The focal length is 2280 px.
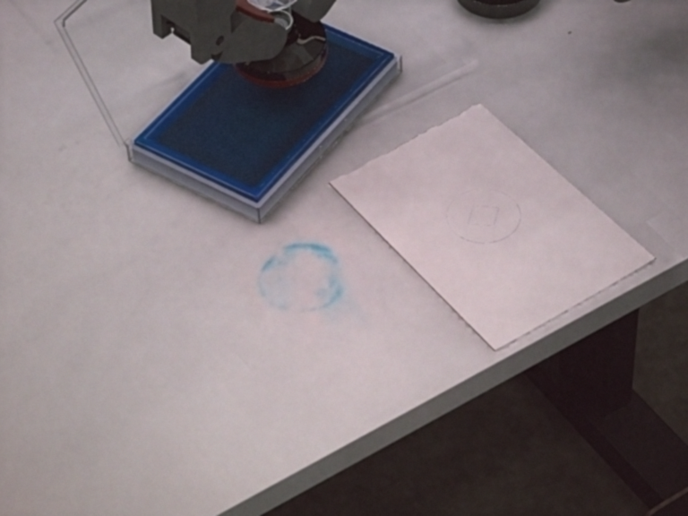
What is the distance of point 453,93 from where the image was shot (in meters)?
1.268

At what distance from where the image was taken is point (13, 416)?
1.128m

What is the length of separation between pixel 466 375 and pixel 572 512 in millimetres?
696

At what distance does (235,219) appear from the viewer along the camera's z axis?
3.972 ft

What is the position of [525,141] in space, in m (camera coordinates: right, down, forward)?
(0.099, -0.064, 1.241)

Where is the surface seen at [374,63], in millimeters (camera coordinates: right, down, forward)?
(17, -108, 1267)

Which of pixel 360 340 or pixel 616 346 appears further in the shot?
pixel 616 346

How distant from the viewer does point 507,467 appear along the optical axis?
1.837 meters

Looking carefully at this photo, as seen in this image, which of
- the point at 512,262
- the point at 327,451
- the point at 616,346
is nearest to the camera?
the point at 327,451

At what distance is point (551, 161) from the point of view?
1230 millimetres

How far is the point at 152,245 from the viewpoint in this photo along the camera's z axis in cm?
120.1

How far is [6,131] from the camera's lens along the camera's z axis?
49.70 inches

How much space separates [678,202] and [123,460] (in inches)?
12.88

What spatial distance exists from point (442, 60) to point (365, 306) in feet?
0.613

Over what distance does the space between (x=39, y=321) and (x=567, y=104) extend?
316 mm

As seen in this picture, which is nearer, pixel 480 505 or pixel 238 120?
pixel 238 120

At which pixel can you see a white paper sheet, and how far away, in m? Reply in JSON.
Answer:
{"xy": [498, 203], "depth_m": 1.210}

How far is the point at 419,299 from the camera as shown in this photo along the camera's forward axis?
3.834ft
